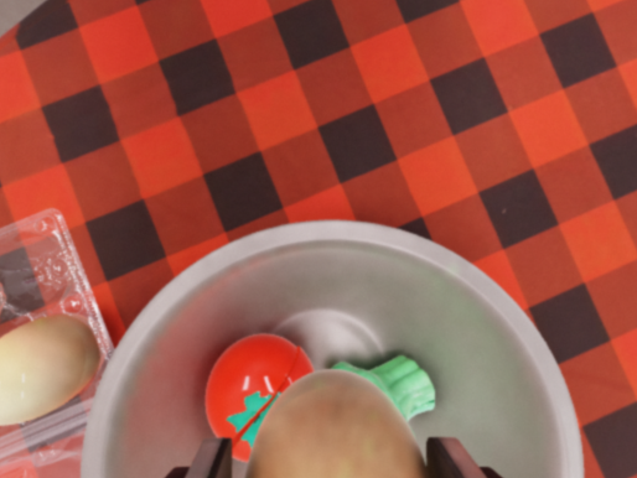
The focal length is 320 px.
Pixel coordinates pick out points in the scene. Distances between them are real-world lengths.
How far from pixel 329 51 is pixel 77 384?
23.5cm

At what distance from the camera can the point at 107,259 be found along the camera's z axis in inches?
7.70

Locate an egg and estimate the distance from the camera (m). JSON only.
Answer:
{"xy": [70, 353], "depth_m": 0.155}

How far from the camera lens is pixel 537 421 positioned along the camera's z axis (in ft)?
0.485

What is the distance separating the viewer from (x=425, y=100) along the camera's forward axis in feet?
0.656

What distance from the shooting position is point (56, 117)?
0.606 feet

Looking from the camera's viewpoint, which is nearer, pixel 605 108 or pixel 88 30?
pixel 88 30

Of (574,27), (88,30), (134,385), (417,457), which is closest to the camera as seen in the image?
(417,457)

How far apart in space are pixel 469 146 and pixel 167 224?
20.1 centimetres

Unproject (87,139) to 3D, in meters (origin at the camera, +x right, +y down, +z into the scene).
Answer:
(-0.149, -0.066, 0.187)

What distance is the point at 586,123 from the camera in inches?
8.18

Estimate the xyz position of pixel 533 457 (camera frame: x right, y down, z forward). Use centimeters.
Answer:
(9.0, 8.9, 15.3)

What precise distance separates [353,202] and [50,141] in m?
0.199

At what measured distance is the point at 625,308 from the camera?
0.220 meters

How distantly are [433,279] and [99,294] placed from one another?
19.6 cm

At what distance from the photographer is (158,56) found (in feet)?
0.608

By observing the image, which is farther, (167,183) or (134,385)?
(167,183)

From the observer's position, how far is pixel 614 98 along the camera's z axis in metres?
0.208
